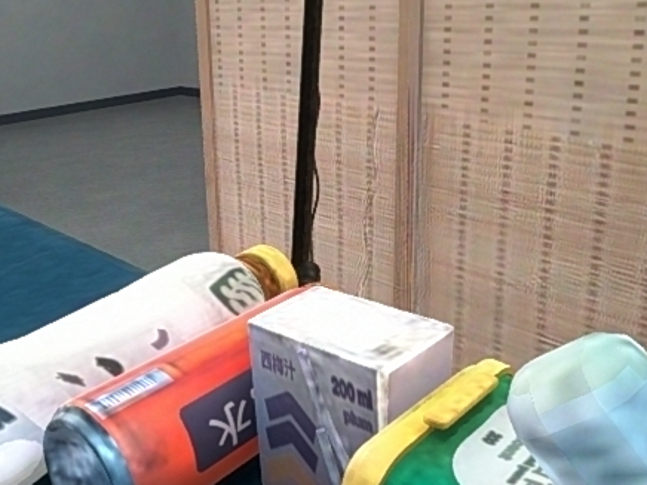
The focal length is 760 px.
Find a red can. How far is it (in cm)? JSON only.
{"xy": [101, 438], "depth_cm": 26.3}
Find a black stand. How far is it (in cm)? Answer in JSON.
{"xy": [313, 2], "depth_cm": 69.6}
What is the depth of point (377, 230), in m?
1.180
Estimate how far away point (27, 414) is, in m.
0.291
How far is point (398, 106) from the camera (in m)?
1.082
